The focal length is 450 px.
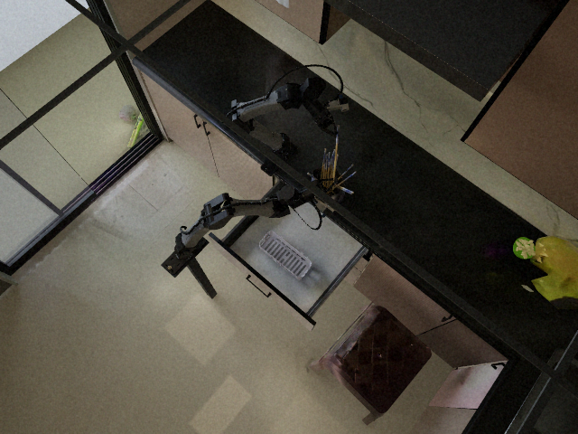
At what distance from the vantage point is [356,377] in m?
2.16

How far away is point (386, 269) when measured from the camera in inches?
83.64

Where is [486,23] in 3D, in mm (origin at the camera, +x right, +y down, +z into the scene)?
(488, -477, 1106)

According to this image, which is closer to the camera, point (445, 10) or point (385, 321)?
point (445, 10)

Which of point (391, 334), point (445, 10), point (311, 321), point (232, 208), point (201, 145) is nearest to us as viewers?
point (445, 10)

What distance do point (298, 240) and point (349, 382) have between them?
725 millimetres

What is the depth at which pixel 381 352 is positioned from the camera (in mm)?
2206

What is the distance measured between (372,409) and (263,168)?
126.1 cm

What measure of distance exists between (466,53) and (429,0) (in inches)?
6.67

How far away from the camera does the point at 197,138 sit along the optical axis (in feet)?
8.63

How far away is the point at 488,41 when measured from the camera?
110.6cm

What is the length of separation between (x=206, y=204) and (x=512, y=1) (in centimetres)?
111.8

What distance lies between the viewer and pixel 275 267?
213.4 cm

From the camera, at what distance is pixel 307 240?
7.161ft

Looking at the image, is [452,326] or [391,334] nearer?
[452,326]

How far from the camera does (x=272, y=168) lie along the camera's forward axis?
2084mm

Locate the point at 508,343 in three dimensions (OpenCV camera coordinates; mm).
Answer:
(108, 62, 220)

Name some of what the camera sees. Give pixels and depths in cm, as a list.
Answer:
- slotted plastic tray [267,240]: 217.4 cm
- yellow bag [560,258]: 191.2 cm
- brown stool [366,372]: 216.9 cm
